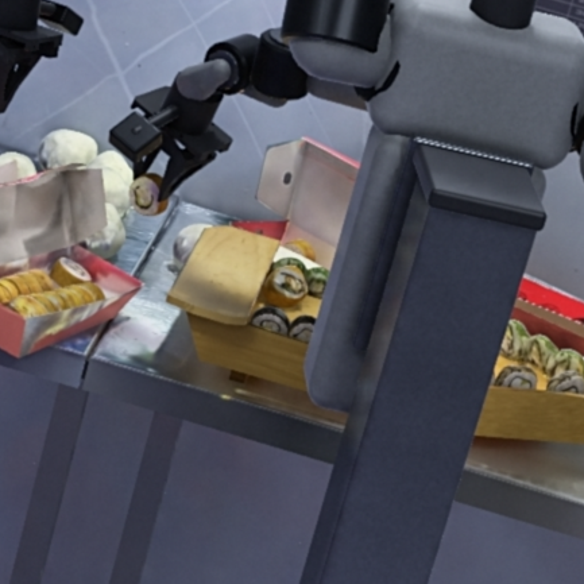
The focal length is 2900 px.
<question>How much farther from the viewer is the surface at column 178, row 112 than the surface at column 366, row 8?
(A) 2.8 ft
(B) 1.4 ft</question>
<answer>B</answer>
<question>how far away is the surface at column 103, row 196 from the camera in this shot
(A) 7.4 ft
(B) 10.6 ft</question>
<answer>B</answer>
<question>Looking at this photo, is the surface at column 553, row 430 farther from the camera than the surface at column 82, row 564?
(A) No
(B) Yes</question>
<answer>A</answer>
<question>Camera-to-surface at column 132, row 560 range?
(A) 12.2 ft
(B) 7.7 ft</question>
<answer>A</answer>
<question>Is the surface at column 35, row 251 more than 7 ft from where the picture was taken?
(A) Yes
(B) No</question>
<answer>A</answer>
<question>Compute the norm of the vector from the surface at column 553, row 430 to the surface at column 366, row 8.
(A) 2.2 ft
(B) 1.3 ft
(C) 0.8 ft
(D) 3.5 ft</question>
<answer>A</answer>
